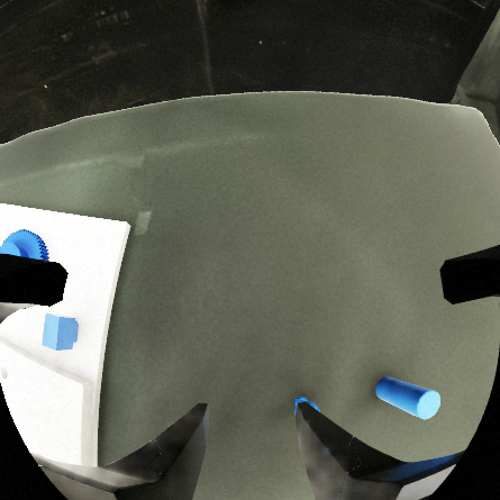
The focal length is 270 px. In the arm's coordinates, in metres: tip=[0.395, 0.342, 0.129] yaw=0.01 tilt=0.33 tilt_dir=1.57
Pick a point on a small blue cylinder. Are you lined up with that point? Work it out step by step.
Small blue cylinder: at (410, 402)
Where the gripper would land: (250, 386)
Error right in the image ≈ 0.082 m
Error up in the image ≈ -0.009 m
Image right, in the arm's axes = (cos(yaw), sin(yaw)) = (cos(0.01), sin(0.01)) = (1.000, 0.010)
Image up, in the arm's axes = (-sin(yaw), cos(yaw)) = (-0.010, 1.000)
Move = error right · image right + error up · image up = 0.082 · (1.000, 0.010) + (-0.009) · (-0.010, 1.000) = (0.082, -0.008) m
New position = tip + move = (0.395, 0.342) + (0.082, -0.008) = (0.477, 0.334) m
Length of the move = √(0.082² + (-0.008)²) = 0.082 m
Lined up (within 0.02 m)? 0.082 ≥ 0.02, so no
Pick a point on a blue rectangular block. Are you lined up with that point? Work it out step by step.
Blue rectangular block: at (63, 332)
Where the gripper would land: (250, 386)
Error right in the image ≈ -0.114 m
Error up in the image ≈ 0.026 m
Image right, in the arm's axes = (cos(yaw), sin(yaw)) = (cos(0.01), sin(0.01)) = (1.000, 0.010)
Image up, in the arm's axes = (-sin(yaw), cos(yaw)) = (-0.010, 1.000)
Move = error right · image right + error up · image up = -0.114 · (1.000, 0.010) + 0.026 · (-0.010, 1.000) = (-0.114, 0.025) m
New position = tip + move = (0.395, 0.342) + (-0.114, 0.025) = (0.281, 0.367) m
Length of the move = √((-0.114)² + 0.025²) = 0.117 m
Lined up (within 0.02 m)? 0.117 ≥ 0.02, so no
